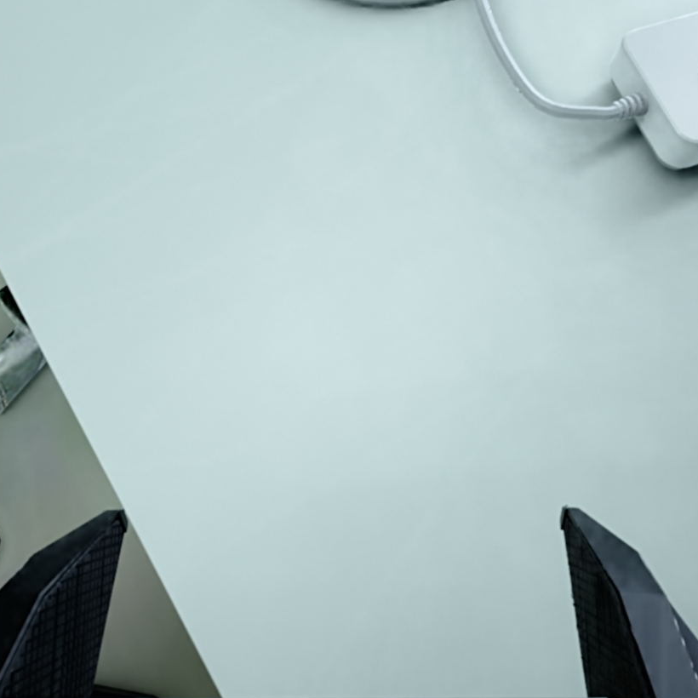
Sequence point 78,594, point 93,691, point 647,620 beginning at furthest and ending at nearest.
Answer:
point 93,691 → point 78,594 → point 647,620

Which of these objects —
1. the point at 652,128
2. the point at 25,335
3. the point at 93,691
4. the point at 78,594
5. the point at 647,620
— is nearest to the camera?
the point at 647,620

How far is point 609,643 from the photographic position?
10.2cm

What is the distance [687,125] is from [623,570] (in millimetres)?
256

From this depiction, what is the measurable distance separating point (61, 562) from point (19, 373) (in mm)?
949

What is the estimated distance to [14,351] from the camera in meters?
0.98

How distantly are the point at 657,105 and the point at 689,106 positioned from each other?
0.01m

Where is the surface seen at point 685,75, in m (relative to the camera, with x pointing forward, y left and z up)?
(0.306, -0.154, 0.125)

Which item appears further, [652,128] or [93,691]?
[93,691]

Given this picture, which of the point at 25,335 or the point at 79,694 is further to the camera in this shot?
the point at 25,335

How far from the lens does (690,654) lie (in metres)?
0.10

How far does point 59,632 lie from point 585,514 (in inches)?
3.59

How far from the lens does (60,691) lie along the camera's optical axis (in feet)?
0.36

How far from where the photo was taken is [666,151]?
30.6 cm

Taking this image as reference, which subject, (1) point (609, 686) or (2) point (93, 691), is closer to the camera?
(1) point (609, 686)

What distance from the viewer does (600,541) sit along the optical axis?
115 mm

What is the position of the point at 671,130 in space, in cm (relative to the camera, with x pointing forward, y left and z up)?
(29.8, -14.3, 9.7)

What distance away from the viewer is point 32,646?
0.332 feet

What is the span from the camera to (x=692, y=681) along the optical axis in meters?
0.09

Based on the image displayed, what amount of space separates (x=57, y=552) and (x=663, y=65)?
0.32 metres

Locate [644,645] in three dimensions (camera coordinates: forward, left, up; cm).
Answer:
(9.2, -4.1, -4.1)

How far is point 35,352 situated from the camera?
3.218 ft

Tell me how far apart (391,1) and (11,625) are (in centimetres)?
33.9
